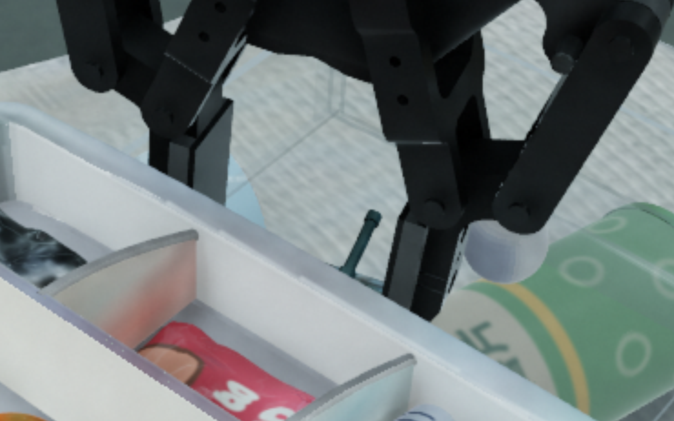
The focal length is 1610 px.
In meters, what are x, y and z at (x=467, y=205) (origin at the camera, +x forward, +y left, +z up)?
(0.353, -0.028, 0.001)

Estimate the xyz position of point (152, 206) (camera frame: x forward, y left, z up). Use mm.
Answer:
(355, 41, 1)

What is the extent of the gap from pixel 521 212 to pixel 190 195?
72 millimetres

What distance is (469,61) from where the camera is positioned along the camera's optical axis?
349mm

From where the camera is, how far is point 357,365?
1.106 feet

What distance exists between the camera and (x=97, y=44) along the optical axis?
0.36m

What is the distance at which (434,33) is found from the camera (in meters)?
0.33

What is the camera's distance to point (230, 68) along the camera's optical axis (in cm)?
37.4

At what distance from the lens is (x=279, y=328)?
34.7 centimetres

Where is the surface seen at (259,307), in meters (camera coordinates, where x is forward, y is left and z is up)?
(0.348, 0.017, -0.021)

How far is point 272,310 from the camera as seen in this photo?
0.35 metres

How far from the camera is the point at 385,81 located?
32.9cm

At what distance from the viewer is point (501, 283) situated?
446 millimetres
